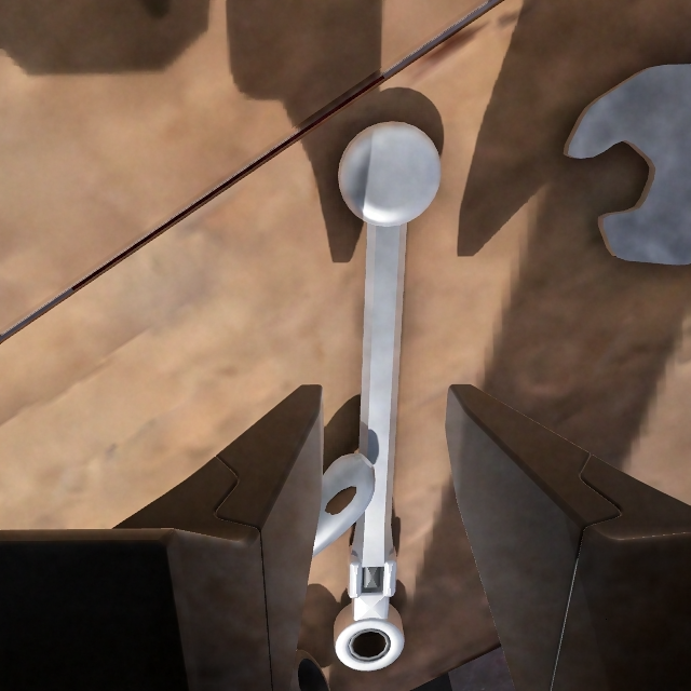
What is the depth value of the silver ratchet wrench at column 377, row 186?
11.7 cm
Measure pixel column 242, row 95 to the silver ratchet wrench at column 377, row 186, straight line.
3.3 cm
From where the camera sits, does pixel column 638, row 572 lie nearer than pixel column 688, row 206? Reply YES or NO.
YES
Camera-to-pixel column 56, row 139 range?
11.9 cm
